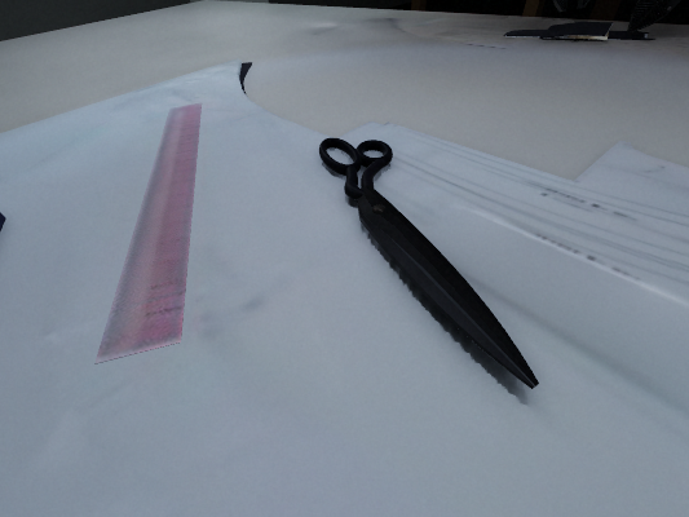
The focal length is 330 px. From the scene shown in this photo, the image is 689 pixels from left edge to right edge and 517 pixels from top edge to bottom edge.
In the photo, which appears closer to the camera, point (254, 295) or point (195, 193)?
point (254, 295)

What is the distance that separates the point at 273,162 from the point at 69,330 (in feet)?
0.794

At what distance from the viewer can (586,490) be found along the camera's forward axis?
0.465ft

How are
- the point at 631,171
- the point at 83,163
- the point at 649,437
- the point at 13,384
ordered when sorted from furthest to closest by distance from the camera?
the point at 83,163
the point at 631,171
the point at 13,384
the point at 649,437

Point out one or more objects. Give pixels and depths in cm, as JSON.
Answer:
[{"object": "black fabric scissors", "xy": [466, 304], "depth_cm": 18.9}, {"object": "pink clear long ruler", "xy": [140, 291], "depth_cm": 22.7}]

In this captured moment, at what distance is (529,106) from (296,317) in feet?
1.360

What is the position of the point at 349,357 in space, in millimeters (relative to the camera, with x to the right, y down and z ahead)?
(2, 56, 186)

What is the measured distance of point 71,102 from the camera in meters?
0.592

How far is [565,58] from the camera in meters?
0.558

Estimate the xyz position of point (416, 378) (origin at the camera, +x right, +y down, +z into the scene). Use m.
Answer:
(0.037, 0.064, 0.177)

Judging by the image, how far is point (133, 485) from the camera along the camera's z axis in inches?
5.63

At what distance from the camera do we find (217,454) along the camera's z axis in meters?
0.152

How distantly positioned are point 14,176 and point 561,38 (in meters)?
0.894

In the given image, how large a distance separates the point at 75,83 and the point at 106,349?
82.5cm

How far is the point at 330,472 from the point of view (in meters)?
0.146

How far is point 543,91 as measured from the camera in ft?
1.530

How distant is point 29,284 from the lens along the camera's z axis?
0.237m

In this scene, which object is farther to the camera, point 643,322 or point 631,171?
point 631,171
